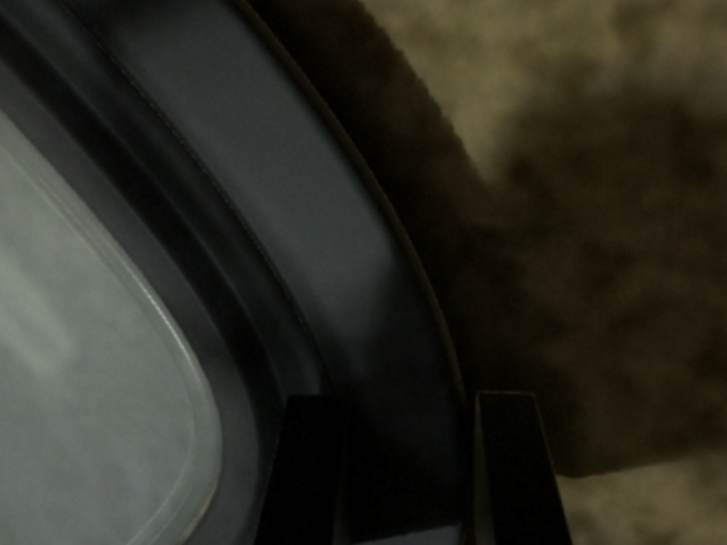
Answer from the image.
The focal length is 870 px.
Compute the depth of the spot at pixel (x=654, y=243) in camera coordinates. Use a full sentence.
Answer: The distance from the camera to the spot at pixel (x=654, y=243) is 10.5 cm.
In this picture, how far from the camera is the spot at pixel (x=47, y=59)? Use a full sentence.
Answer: Seen from the camera, the spot at pixel (x=47, y=59) lies at a depth of 11.2 cm.
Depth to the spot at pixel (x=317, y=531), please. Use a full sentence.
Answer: The camera is separated from the spot at pixel (x=317, y=531) by 8.2 cm.
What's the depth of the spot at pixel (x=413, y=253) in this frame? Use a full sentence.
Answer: The distance between the lens and the spot at pixel (x=413, y=253) is 10.1 cm.
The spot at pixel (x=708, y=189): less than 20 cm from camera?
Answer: yes
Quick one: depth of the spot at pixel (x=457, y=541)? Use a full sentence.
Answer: The spot at pixel (x=457, y=541) is at a depth of 10.9 cm.
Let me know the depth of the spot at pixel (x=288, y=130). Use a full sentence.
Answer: The spot at pixel (x=288, y=130) has a depth from the camera of 9.8 cm.
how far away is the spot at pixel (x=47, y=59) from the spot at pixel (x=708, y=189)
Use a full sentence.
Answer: The estimated distance from the spot at pixel (x=47, y=59) to the spot at pixel (x=708, y=189) is 8.2 cm.
